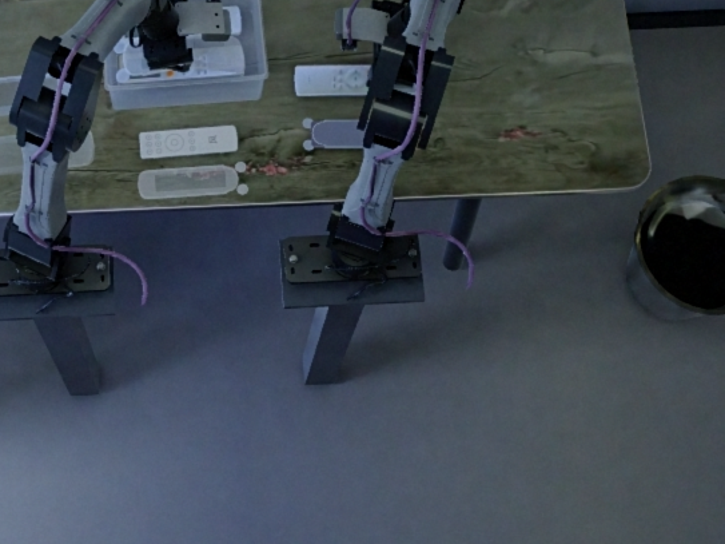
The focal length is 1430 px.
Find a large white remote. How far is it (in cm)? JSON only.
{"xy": [354, 76], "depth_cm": 225.0}
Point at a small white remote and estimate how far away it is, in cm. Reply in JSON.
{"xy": [199, 142], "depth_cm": 221.3}
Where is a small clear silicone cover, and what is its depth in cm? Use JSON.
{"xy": [166, 183], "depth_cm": 220.2}
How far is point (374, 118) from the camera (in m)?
1.785
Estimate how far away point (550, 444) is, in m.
2.787
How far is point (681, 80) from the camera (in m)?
3.072
